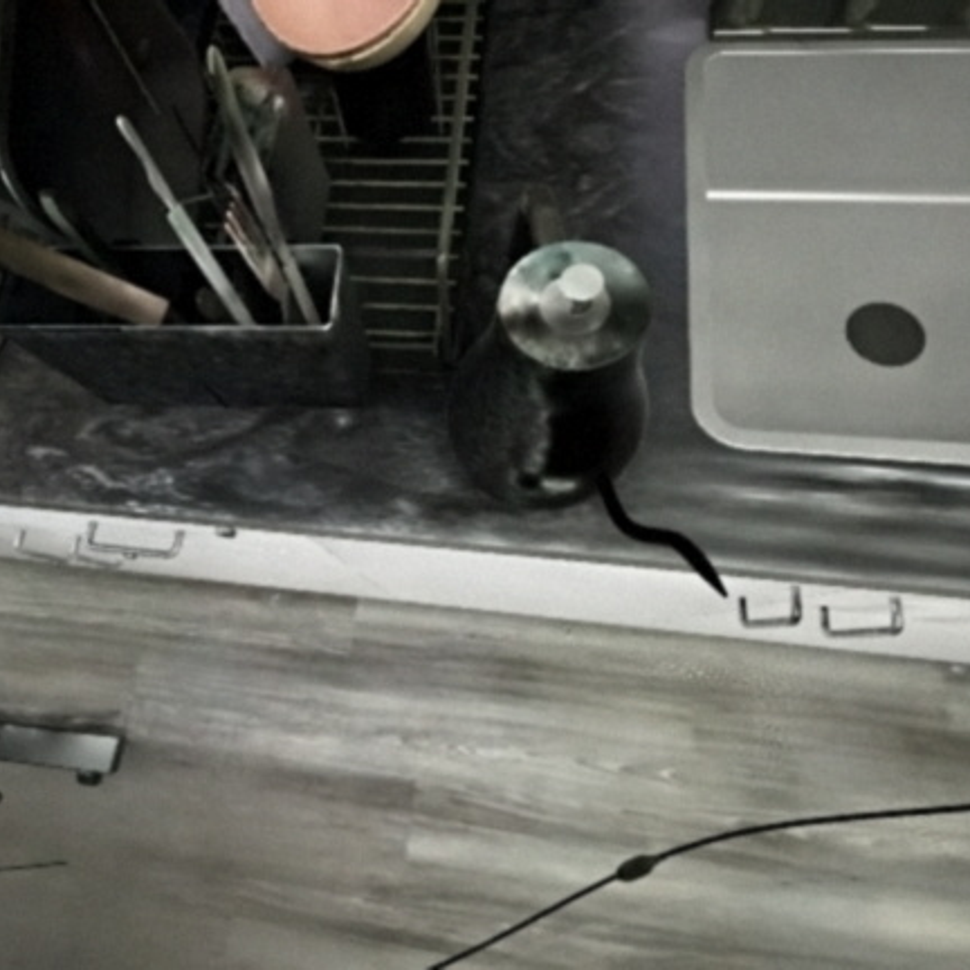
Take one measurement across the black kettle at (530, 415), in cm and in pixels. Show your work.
Real size ≈ 13.5 cm
Edges: (449, 436), (646, 386)
Size in pixels = √((646 - 449)² + (436 - 386)²) = 203 px
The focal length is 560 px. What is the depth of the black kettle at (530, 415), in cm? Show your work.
Depth = focal length × real size / size in pixels = 560 × 13.5 / 203 = 37.2 cm
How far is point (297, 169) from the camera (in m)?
0.397
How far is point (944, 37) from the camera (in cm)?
51.4
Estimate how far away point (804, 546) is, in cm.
40.2
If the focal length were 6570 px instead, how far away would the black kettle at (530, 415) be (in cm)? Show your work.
Depth = focal length × real size / size in pixels = 6570 × 13.5 / 203 = 436.9 cm
